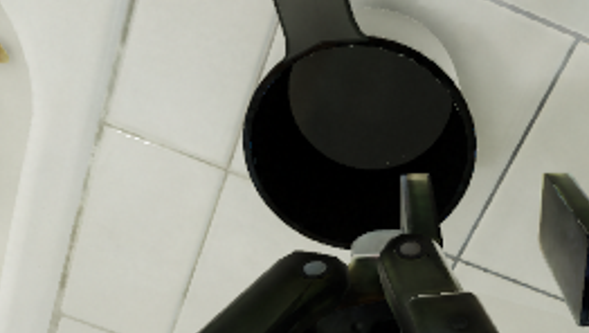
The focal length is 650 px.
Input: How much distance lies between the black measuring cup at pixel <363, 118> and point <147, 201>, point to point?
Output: I'd say 4.3 inches.
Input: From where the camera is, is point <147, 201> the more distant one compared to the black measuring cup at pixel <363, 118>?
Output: yes
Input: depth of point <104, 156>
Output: It's about 11.8 inches away.
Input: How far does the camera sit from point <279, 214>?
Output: Roughly 8.8 inches.
